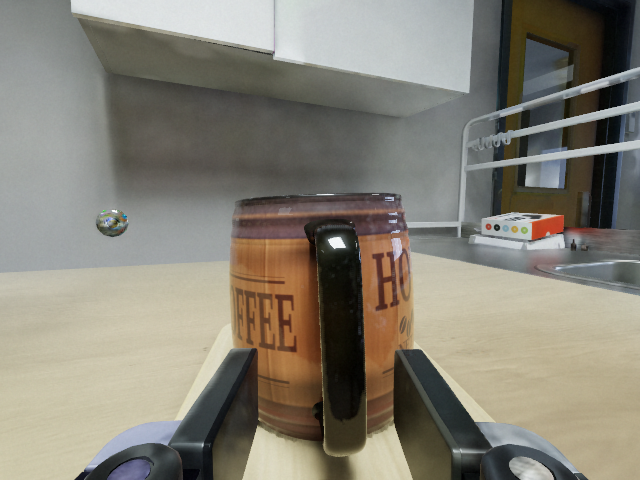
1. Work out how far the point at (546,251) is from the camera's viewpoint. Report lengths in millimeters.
921 millimeters
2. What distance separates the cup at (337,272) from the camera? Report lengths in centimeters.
10.0 centimeters
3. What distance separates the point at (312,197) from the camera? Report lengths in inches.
5.1 inches
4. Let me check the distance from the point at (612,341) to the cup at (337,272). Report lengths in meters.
0.304 meters
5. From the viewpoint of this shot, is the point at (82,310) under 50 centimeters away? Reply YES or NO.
YES
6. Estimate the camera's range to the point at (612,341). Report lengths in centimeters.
27.3 centimeters
